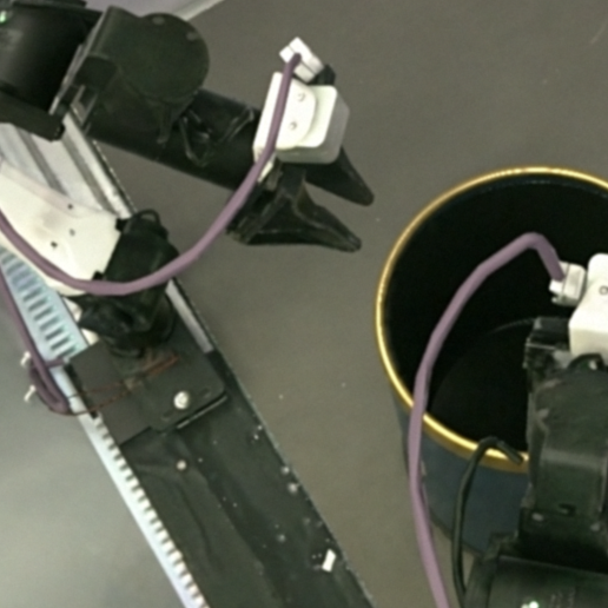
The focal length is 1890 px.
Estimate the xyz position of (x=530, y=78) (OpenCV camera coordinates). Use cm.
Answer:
(20.3, -20.2, 169.1)

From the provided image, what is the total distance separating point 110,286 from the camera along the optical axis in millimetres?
1136

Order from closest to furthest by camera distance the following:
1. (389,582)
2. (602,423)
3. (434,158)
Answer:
(602,423)
(389,582)
(434,158)

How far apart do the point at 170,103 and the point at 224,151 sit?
0.08m

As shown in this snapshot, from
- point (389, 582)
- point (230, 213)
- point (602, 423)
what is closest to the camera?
point (602, 423)

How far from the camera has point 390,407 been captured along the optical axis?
159.0cm

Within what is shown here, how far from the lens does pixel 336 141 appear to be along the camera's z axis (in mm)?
1144

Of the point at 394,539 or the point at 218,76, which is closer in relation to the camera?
the point at 394,539

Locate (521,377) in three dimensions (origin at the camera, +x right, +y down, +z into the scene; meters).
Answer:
(0.181, 0.061, 1.573)

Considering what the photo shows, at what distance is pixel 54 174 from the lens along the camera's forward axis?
172.5 centimetres

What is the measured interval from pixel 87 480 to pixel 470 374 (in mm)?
336

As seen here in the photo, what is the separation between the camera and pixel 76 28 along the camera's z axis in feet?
3.93

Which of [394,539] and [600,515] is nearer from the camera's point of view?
[600,515]

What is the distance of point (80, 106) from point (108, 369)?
26.7cm

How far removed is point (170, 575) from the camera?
5.123 ft

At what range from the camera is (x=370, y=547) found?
1546 millimetres

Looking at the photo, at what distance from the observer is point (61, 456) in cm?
161.7

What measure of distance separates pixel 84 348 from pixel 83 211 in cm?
20.8

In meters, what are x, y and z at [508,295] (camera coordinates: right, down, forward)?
(0.168, -0.007, 1.548)

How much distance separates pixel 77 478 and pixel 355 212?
334 mm

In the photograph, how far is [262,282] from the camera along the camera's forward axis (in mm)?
1652

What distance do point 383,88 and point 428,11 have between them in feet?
0.29

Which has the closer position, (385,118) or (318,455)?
(318,455)
